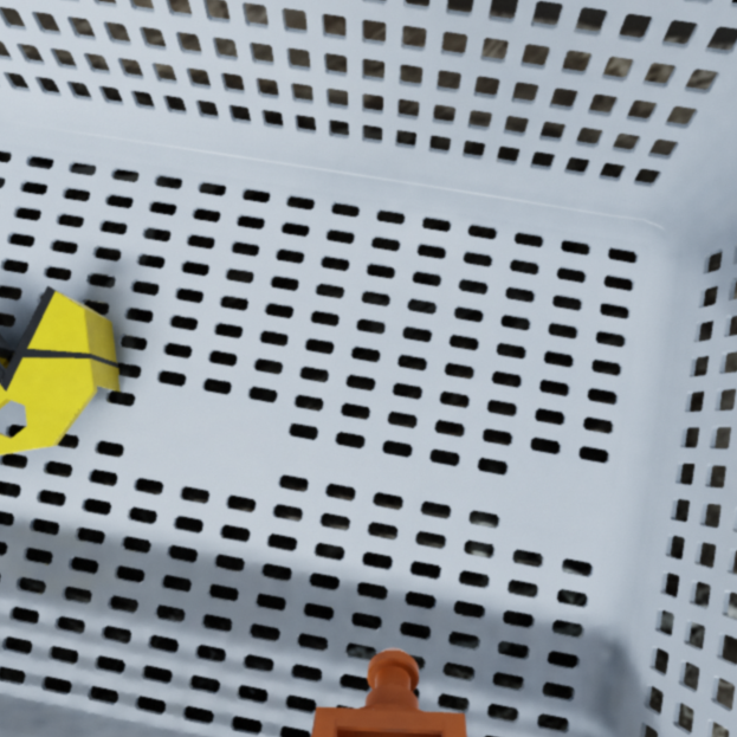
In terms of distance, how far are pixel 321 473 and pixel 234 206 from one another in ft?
0.303

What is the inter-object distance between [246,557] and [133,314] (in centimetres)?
9.0

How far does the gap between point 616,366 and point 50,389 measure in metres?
0.176

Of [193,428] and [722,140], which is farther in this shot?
[193,428]

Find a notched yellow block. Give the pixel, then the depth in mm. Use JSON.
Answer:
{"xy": [40, 374], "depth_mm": 225}

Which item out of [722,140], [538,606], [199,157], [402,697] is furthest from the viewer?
[199,157]

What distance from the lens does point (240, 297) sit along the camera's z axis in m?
0.247

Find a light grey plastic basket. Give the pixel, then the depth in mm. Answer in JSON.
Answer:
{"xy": [666, 243], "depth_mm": 241}

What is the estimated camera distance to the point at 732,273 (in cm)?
21.2

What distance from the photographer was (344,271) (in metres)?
0.246

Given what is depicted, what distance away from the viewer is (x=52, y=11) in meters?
0.210

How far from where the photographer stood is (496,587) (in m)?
0.232

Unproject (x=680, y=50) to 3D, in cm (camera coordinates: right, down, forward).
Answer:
(7.5, -7.7, 18.3)

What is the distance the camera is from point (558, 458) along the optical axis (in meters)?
0.235

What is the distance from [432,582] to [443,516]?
21 mm

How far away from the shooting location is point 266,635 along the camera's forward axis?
0.787 feet

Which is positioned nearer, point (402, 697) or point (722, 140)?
point (402, 697)

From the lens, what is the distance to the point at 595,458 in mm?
242

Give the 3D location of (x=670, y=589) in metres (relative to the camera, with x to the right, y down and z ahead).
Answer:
(0.094, 0.069, 0.236)
